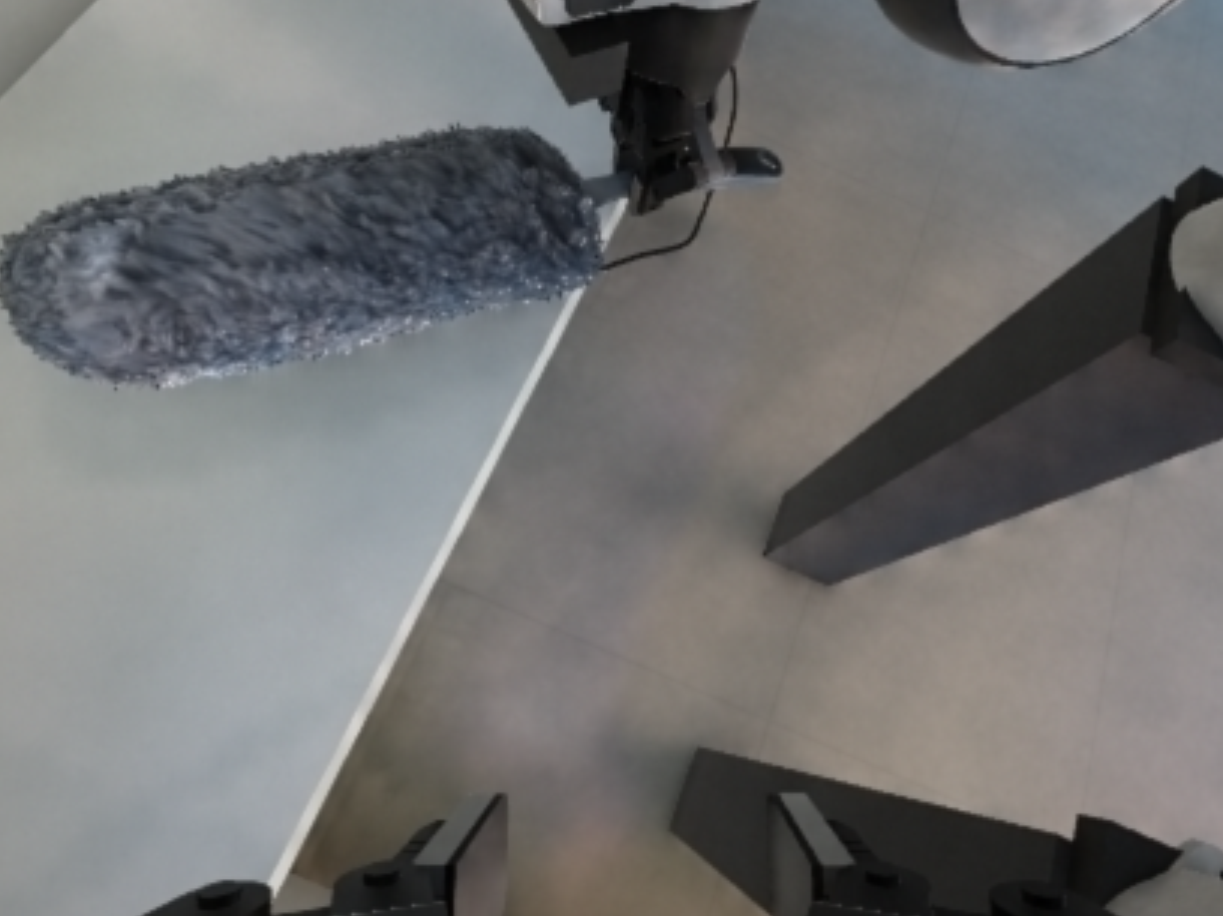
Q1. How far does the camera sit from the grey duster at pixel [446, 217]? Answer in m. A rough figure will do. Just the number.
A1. 0.39

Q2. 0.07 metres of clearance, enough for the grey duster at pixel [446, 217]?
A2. No.

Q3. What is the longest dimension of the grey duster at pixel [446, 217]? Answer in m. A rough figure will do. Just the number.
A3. 0.31

